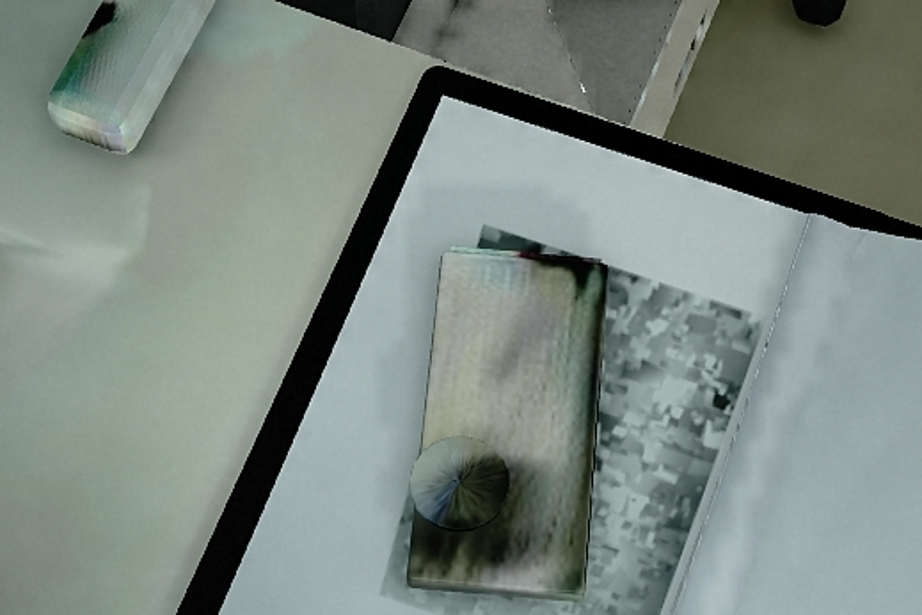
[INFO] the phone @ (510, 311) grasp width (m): 0.08
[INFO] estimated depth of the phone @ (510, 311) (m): 1.02
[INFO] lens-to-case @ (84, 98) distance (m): 1.04
